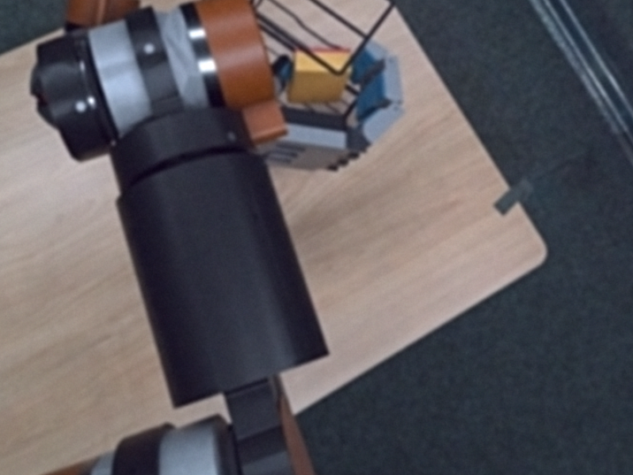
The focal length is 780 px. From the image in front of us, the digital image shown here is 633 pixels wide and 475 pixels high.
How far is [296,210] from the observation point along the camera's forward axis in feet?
3.380

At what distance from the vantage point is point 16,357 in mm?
954

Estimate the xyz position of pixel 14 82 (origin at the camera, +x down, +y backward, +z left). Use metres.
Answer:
(-0.205, -1.015, 0.400)

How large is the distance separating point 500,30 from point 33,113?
121.9 centimetres

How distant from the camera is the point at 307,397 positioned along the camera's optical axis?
3.241 ft

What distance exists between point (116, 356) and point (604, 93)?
1.324 meters

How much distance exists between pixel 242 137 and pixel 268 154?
0.329 meters

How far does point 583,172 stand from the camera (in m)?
1.801

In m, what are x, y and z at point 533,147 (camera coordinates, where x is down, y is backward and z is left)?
(-0.212, -1.796, -0.507)

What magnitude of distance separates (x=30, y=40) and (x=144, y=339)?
3.266 feet

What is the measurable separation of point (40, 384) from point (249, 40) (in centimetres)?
60.6

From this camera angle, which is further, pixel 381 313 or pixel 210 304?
pixel 381 313

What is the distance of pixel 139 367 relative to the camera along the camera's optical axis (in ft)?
3.181

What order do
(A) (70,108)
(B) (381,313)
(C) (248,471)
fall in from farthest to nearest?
(B) (381,313)
(A) (70,108)
(C) (248,471)

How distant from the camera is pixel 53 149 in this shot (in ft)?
3.299

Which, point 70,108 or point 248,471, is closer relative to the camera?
point 248,471

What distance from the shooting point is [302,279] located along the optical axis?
1.699ft

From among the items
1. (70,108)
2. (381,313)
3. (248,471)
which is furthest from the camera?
(381,313)

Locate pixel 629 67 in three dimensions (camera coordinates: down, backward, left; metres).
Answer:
(-0.418, -1.873, -0.771)

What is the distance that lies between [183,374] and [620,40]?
5.674ft

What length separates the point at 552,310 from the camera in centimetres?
172.5

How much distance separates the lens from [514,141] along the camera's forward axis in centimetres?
179.3
